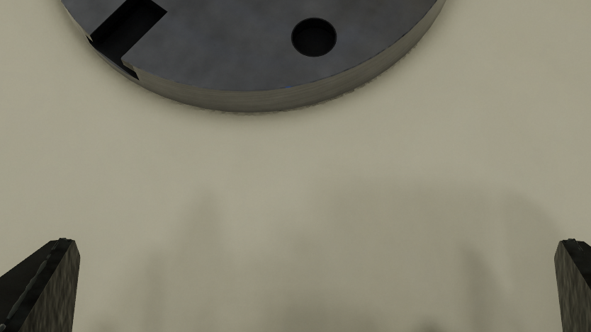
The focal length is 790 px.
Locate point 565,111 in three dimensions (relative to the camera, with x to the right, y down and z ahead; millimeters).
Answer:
(81, -16, 236)

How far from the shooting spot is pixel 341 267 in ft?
0.724

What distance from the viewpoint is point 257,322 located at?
0.216 metres

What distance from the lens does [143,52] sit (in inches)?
9.15

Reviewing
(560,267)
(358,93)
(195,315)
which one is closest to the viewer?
(560,267)

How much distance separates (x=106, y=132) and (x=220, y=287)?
6.0 centimetres

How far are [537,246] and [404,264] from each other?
3.8 cm

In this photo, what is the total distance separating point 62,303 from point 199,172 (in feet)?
0.355

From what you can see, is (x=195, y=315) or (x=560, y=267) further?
(x=195, y=315)

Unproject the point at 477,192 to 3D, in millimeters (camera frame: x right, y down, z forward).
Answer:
(53, 8, 228)

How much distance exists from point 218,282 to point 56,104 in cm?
7.6

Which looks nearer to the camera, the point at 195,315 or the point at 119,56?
the point at 195,315

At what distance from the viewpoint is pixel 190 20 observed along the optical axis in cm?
23.6

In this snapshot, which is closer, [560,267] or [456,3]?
[560,267]

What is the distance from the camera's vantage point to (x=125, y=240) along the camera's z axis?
22.7 centimetres

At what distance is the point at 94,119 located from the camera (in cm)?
24.2

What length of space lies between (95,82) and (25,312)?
14.3 cm

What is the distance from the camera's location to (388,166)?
23.2cm

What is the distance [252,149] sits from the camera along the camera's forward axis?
0.774ft

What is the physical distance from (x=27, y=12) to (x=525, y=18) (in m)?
0.159

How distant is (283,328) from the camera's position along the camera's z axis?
215 millimetres

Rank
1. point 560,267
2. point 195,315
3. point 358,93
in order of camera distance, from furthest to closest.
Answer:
point 358,93 → point 195,315 → point 560,267

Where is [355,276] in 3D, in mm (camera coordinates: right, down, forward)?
(17, 31, 220)
